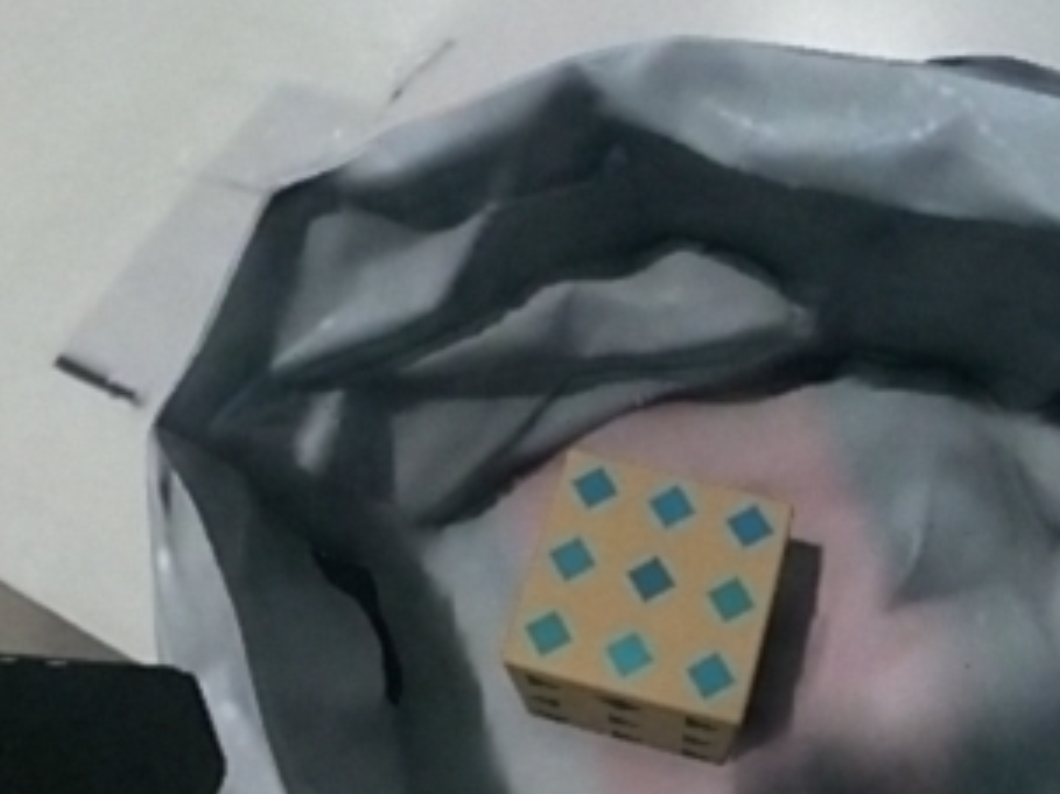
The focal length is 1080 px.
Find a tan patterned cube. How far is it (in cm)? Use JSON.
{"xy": [683, 641], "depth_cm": 25.0}
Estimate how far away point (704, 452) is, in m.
0.33
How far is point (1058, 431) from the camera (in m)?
0.32
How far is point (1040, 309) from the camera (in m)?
0.27
